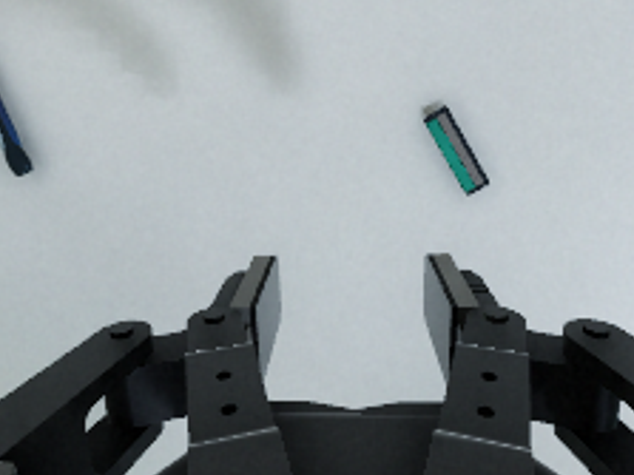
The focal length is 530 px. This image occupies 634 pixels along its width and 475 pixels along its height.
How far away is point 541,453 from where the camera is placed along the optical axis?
27.2 centimetres

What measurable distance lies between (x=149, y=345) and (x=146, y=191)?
14.3 centimetres

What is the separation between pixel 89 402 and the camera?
97mm

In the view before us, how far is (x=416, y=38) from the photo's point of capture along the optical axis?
0.209m

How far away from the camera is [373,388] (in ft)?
0.873

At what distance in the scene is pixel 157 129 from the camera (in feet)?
0.754

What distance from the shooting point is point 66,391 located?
0.094 m

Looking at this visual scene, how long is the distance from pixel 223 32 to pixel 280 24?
24 millimetres

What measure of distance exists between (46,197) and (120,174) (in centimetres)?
3.9

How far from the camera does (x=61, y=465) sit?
9.2cm

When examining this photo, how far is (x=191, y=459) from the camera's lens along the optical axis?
68mm

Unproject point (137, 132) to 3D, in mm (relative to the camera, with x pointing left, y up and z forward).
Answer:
(82, 49, 231)

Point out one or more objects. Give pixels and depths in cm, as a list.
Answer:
- blade cartridge (473,174): 22.2 cm

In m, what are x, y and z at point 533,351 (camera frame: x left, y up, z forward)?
(-0.044, -0.022, 0.111)
